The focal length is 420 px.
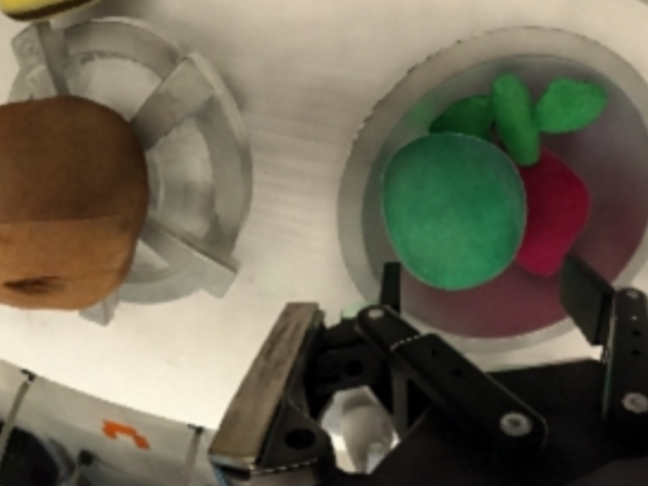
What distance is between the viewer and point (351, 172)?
16.4 cm

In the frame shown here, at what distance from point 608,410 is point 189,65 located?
0.147m

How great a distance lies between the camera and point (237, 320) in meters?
0.212

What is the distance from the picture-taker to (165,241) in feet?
0.530

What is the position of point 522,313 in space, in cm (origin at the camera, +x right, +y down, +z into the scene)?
(10.9, 4.1, 21.3)

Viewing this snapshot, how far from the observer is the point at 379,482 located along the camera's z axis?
0.219 ft

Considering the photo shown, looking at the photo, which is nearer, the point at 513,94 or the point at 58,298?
the point at 58,298

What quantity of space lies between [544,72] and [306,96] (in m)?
0.110

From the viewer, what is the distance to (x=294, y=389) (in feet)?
0.305

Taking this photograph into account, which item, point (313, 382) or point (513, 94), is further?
point (513, 94)

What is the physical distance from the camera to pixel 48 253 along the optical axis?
106 mm

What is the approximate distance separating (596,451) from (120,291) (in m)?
0.203

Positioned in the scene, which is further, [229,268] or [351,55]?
[229,268]

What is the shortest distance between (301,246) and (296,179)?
3.1cm

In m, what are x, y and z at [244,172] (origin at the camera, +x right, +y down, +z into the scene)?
(-0.031, -0.027, 0.160)

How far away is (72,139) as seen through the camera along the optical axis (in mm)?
109

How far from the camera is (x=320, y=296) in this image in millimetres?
200
